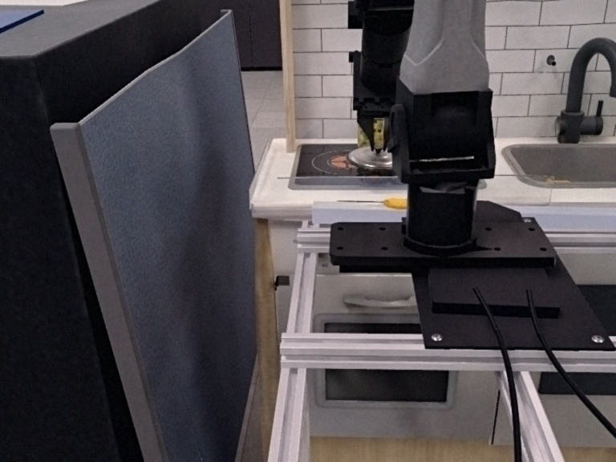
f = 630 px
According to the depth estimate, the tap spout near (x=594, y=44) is 0.939 m from the camera.
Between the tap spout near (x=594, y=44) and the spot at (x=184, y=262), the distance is 0.723 m.
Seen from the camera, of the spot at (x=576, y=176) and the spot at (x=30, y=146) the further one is the spot at (x=576, y=176).
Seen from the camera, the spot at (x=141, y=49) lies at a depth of 1.036 m.
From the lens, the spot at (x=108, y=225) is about 0.751 m away.
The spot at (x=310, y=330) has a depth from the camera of 0.537 m.
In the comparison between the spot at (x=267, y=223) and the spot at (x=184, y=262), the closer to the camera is the spot at (x=267, y=223).
